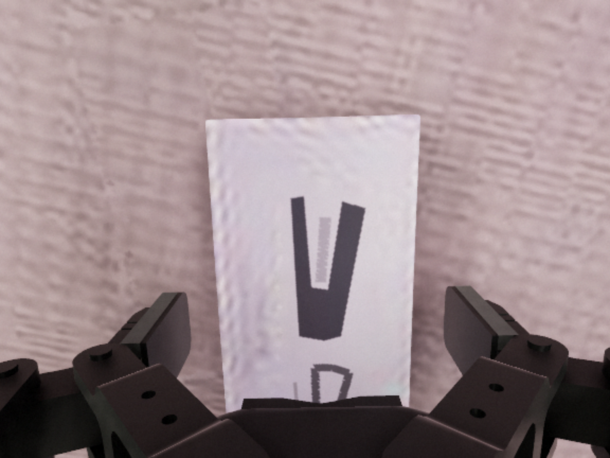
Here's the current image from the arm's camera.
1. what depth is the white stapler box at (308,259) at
0.137 m or so.
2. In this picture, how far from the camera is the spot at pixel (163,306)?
Estimated at 0.131 m.
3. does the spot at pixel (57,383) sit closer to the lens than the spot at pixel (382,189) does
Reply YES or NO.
YES
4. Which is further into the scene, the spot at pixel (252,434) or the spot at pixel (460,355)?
That's the spot at pixel (460,355).
